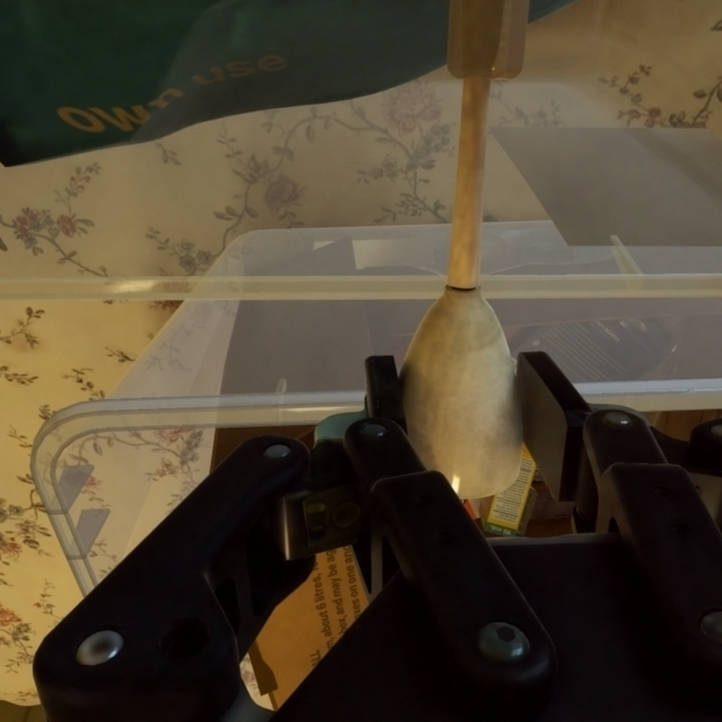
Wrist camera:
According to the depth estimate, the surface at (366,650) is 81 mm from the camera.
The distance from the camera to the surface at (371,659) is 80 mm.
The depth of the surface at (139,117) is 271 mm.
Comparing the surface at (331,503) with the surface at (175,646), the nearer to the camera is the surface at (175,646).
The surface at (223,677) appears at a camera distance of 78 mm.
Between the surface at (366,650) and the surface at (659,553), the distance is 40 mm.
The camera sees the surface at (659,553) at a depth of 86 mm.
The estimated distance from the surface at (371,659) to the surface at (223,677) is 18 mm.
